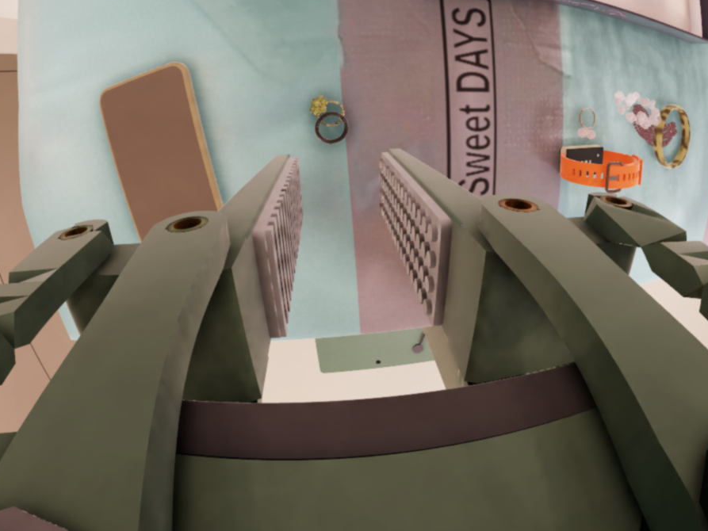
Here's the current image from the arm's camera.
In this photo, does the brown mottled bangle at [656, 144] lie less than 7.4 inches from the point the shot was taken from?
No.
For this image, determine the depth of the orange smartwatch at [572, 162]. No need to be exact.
9 inches.
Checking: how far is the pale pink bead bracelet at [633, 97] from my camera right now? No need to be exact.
9 inches.
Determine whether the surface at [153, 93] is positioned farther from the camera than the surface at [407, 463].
Yes.
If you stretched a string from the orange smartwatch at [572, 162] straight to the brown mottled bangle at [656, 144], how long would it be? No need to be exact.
5 inches.
